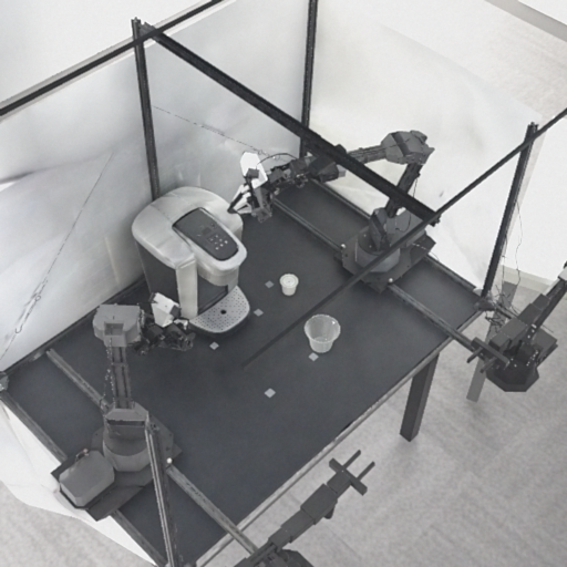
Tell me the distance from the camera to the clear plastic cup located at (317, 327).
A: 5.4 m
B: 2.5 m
B: 2.5 m
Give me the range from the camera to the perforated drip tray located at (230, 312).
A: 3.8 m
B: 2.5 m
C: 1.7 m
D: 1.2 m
B: 2.5 m
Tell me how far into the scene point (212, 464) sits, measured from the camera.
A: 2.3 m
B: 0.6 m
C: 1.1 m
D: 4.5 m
A: 2.3 m
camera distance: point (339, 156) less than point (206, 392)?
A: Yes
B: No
A: Yes
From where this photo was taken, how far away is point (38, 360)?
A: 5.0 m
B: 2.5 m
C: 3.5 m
B: 2.5 m
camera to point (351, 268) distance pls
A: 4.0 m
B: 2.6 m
B: 2.6 m
